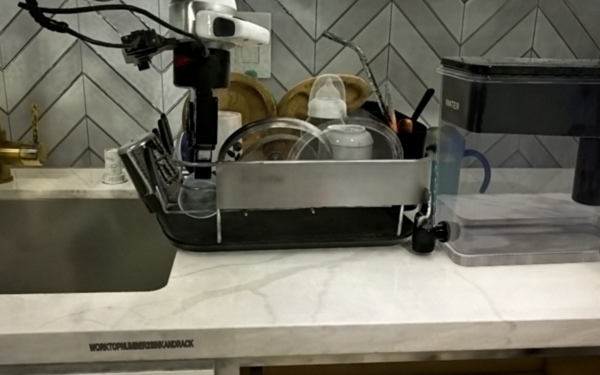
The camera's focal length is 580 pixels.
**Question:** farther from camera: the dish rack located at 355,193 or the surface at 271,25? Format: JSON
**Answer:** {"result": "surface at 271,25"}

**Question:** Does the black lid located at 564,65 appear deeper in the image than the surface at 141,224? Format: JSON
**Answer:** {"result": false}

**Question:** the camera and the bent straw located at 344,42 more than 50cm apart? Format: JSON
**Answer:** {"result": true}

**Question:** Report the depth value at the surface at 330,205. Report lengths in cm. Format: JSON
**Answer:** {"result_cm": 76.3}

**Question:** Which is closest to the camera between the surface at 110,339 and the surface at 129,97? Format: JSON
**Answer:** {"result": "surface at 110,339"}

